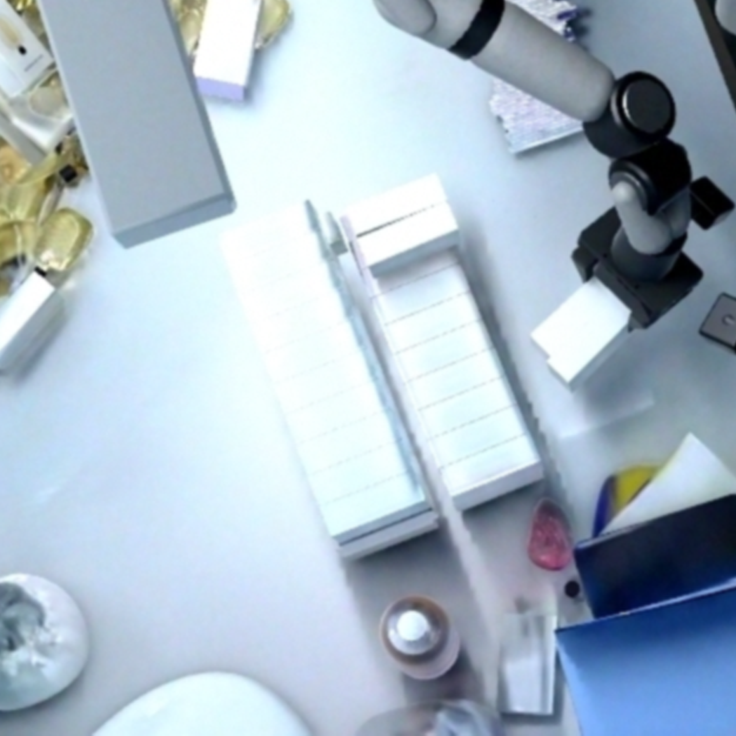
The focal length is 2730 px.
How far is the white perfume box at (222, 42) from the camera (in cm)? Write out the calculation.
True size: about 5.3 cm
Edges: (200, 38), (253, 49)
Size in the image = sqrt((253 - 200)^2 + (49 - 38)^2) = 54 px
Depth = focal length * true size / size in the image = 2730 * 5.3 / 54 = 267.9 cm
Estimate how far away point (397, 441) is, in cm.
240.3
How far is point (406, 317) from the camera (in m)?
2.53
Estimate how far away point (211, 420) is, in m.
2.63
